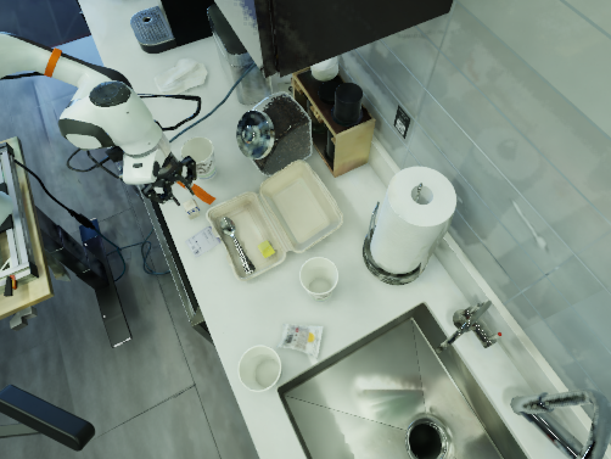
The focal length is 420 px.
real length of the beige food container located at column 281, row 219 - 0.313 m
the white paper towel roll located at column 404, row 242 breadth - 0.138 m
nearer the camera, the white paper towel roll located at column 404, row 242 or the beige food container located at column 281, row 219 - The white paper towel roll
